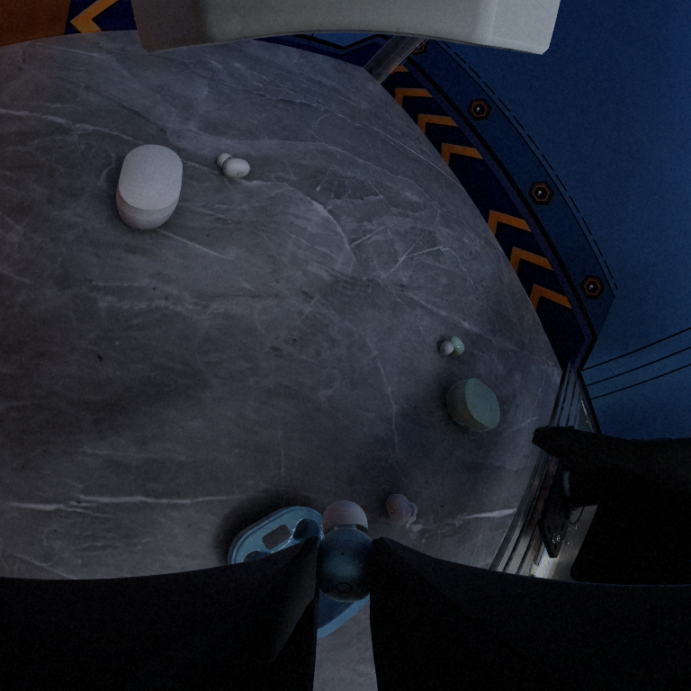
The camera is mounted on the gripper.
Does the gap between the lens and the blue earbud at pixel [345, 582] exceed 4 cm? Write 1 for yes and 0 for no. 1
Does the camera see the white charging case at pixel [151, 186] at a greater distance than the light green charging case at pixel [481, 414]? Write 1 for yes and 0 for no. 0
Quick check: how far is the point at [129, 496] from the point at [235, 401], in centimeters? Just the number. 7.9
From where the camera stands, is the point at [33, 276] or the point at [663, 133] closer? point at [33, 276]
